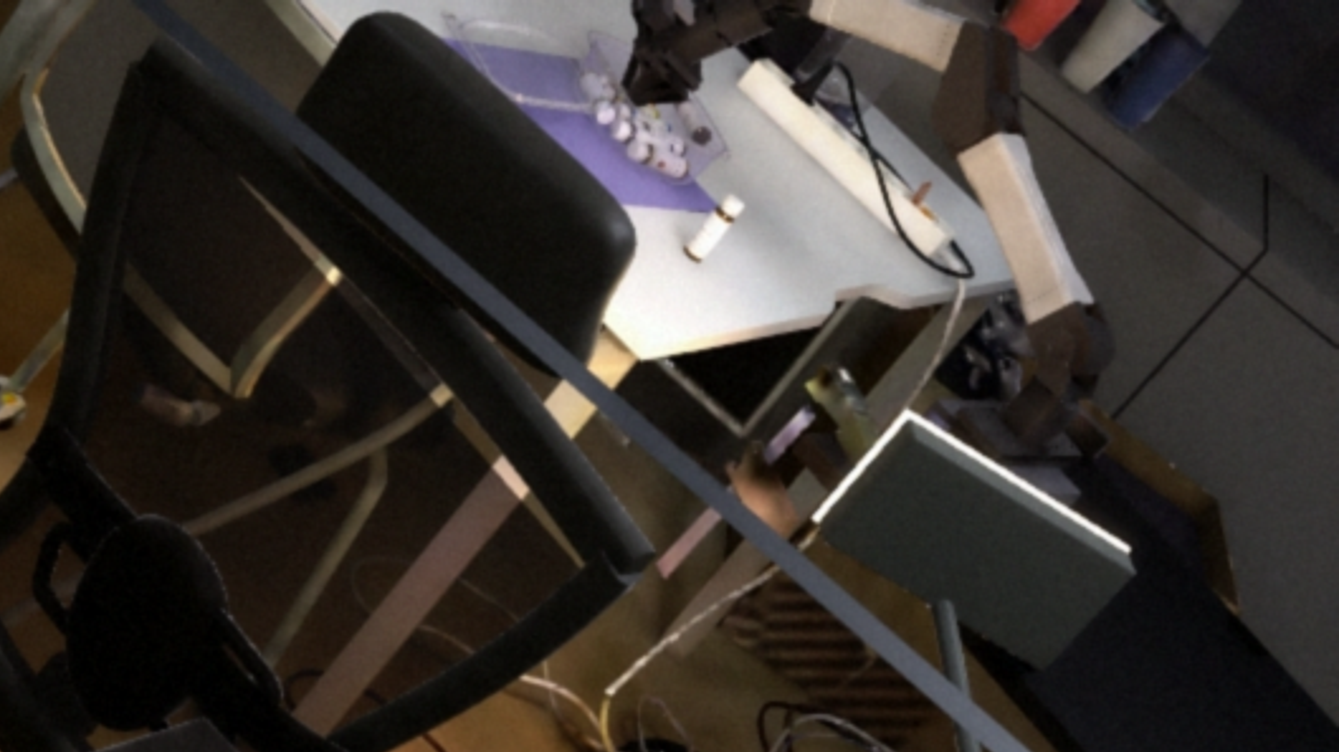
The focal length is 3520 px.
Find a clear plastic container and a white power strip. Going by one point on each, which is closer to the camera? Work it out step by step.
Clear plastic container: at (573, 82), depth ≈ 379.8 cm
White power strip: at (765, 87), depth ≈ 429.2 cm
Depths: 379.8 < 429.2
Answer: clear plastic container
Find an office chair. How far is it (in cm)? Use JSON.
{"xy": [307, 555], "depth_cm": 260.7}
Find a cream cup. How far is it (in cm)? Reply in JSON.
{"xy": [1109, 51], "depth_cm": 510.0}
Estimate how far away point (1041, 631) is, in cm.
280.4
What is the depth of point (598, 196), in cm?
237.8
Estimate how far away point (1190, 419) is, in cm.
526.9
